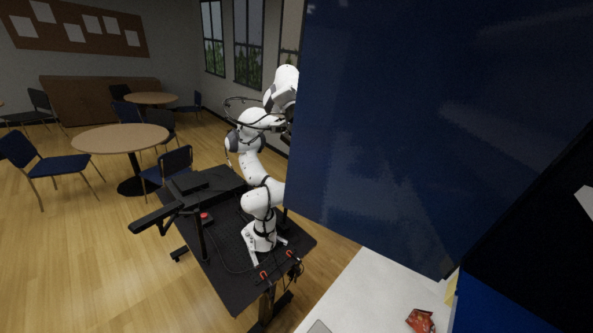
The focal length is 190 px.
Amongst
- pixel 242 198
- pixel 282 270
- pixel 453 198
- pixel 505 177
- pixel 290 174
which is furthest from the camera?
pixel 282 270

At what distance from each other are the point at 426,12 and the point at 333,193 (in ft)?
1.283

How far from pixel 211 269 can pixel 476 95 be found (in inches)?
46.87

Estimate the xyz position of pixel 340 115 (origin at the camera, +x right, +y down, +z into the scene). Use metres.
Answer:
(0.096, -0.112, 0.419)

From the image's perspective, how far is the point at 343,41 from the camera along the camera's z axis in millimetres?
361

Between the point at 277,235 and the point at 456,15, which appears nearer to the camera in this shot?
the point at 456,15

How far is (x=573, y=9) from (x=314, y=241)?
1.221m

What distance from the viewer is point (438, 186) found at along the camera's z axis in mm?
383

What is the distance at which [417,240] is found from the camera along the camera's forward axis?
0.450 m

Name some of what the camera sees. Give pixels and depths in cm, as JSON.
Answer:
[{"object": "orange snack bag", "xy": [420, 320], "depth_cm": 85.6}]

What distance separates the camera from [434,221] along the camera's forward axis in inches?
16.31

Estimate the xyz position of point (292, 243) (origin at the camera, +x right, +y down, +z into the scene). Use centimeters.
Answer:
(-2.7, 48.1, 119.0)

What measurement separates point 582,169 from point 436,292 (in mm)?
1072

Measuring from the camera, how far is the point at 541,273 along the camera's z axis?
340mm

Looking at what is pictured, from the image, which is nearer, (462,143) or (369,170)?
(462,143)

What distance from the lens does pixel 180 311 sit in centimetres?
151.7

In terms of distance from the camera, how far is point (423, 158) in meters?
0.376

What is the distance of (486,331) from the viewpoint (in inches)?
12.89
